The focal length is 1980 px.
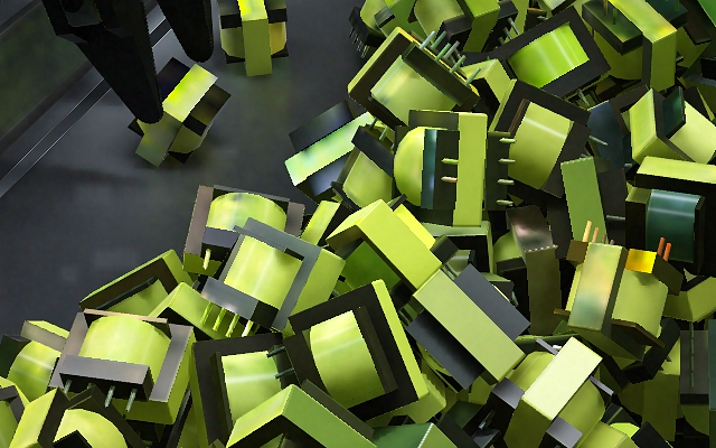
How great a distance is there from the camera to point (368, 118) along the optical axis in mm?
478

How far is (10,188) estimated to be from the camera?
54.2 centimetres

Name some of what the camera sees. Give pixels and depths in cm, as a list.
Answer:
- loose component [297,267]: 39.4 cm

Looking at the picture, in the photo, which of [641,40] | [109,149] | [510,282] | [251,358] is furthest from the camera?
[109,149]

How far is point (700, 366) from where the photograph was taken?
1.370ft

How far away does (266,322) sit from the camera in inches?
15.46

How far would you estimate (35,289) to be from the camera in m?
0.50

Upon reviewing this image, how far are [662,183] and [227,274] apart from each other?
3.90 inches

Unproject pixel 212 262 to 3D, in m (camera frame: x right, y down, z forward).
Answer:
(-0.032, 0.009, 0.436)

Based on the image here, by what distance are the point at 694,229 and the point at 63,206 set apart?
0.19 m

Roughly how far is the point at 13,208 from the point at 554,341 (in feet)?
0.59

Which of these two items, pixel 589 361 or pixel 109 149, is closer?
pixel 589 361

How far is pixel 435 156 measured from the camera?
16.31 inches

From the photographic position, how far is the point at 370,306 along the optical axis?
0.38 metres

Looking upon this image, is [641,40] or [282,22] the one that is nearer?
[641,40]

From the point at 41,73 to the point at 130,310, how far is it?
6.11 inches

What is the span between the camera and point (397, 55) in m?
0.45

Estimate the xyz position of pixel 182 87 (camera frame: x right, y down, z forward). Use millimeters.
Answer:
(-48, -37, 543)
